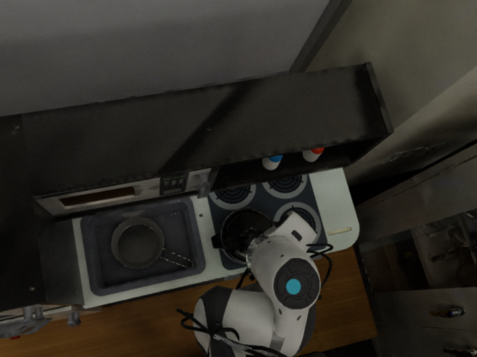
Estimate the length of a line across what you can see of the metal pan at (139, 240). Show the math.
Physical span ≈ 10.4 cm
Edges: (151, 220), (152, 263)
Span in pixels = √((152 - 151)² + (263 - 220)²) = 43 px
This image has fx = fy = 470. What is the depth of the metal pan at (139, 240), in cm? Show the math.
Distance from the camera = focal length · physical span / span in pixels = 470 · 10.4 / 43 = 113.7 cm
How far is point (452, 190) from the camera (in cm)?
123.7
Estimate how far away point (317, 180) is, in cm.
117.3
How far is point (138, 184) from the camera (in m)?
0.770
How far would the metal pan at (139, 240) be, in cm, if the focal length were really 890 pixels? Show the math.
Distance from the camera = focal length · physical span / span in pixels = 890 · 10.4 / 43 = 215.3 cm
